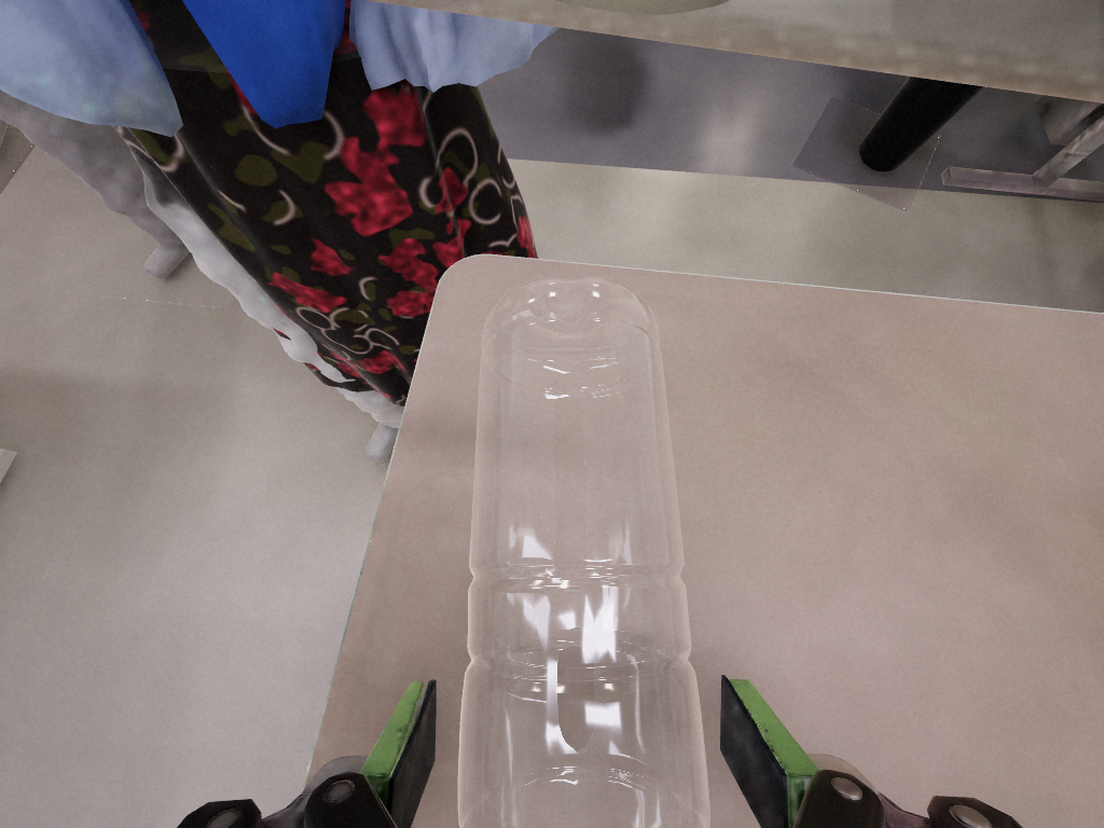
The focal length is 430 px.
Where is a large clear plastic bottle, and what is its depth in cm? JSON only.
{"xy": [541, 682], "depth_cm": 10.9}
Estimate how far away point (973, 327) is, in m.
0.222
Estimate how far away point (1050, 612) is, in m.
0.176
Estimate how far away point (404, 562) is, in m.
0.185
